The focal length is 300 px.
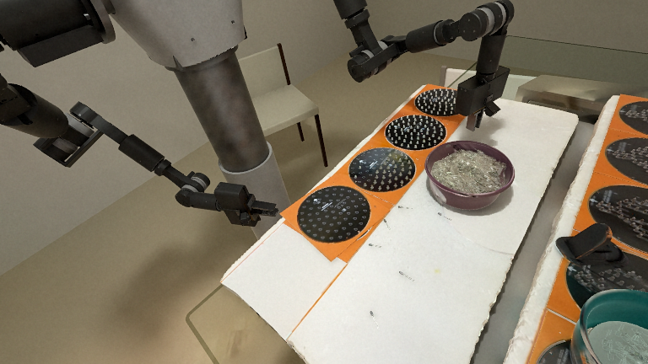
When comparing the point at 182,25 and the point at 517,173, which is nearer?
the point at 182,25

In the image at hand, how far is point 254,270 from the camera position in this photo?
2.288 ft

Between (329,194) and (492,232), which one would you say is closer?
(492,232)

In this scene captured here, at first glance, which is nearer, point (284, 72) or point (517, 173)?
point (517, 173)

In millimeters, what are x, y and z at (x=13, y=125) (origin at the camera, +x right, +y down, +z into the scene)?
(-589, -108, 574)

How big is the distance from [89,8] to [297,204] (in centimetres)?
57.3

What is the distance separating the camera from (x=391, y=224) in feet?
2.401

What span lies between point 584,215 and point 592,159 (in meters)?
0.203

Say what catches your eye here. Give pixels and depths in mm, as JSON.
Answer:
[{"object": "white foam slab", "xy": [570, 205], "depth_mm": 672}]

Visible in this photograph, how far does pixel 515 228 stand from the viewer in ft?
2.213

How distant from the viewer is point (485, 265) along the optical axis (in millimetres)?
624

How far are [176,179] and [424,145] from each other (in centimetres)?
75.4

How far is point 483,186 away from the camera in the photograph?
712 millimetres

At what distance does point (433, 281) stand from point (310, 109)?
4.561 feet

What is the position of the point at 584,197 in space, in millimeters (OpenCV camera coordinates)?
(582, 35, 678)

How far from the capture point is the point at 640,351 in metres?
0.421

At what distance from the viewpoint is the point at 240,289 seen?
66.8cm

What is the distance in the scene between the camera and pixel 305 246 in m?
0.724
